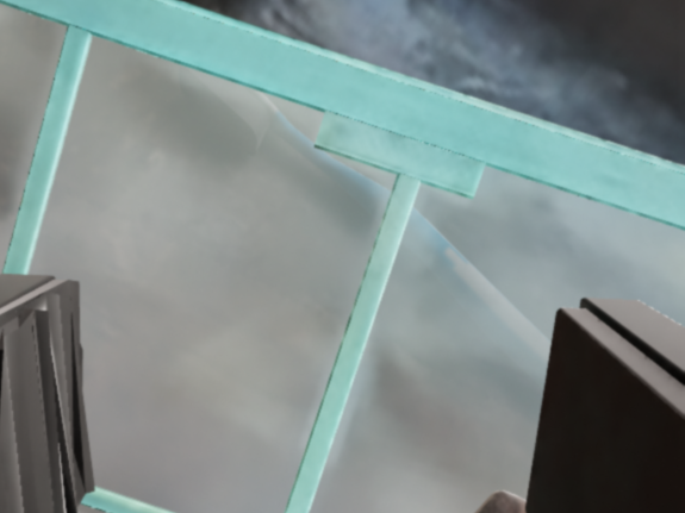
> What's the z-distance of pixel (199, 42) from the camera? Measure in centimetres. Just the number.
15.5
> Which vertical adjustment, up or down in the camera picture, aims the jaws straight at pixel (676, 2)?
up
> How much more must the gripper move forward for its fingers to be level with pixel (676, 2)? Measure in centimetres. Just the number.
12.3
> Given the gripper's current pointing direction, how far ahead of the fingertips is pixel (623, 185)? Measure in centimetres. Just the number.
8.5
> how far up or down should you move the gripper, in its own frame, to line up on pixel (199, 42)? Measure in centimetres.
up: 4.8
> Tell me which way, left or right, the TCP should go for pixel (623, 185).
right
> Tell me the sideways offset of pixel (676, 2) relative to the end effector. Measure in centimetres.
right: 9.0
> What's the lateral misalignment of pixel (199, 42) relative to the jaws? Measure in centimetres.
left: 2.8
